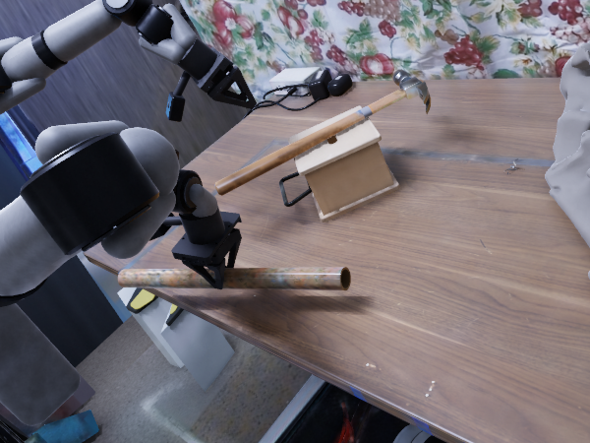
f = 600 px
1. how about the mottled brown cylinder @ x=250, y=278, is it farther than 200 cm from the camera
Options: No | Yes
No
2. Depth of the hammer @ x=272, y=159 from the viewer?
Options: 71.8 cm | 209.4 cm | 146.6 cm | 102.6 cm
102.6 cm
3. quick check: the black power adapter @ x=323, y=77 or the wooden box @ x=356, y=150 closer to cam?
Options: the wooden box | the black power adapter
the wooden box
